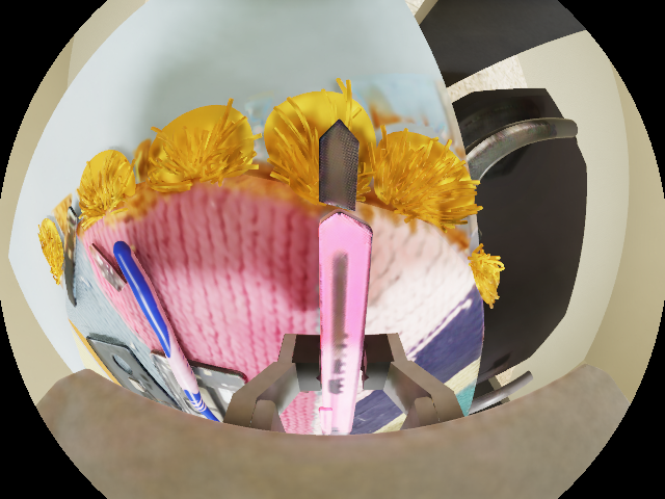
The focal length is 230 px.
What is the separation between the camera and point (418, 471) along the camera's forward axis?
0.095 feet

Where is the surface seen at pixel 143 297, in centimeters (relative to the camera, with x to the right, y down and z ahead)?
(-10.0, 2.6, 9.2)

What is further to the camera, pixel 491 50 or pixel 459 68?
pixel 459 68

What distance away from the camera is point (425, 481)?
2.6 centimetres

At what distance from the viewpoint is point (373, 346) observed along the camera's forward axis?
0.079 m

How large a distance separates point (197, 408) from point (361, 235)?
0.159 m

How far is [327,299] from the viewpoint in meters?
0.074

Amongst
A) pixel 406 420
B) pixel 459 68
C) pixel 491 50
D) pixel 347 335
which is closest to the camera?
pixel 406 420

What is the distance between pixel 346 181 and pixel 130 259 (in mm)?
110

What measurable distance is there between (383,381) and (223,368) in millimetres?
103

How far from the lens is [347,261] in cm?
6.9

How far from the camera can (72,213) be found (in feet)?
0.261

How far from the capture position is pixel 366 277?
7.1cm

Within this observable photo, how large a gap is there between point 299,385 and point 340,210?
0.213ft

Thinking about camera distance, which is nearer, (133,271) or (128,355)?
(133,271)

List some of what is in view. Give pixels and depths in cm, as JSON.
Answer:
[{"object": "pink utility knife", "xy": [349, 263], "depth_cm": 6.9}]

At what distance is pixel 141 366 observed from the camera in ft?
0.424

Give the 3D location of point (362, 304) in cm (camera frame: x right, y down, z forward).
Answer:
(1.0, 1.8, 7.4)
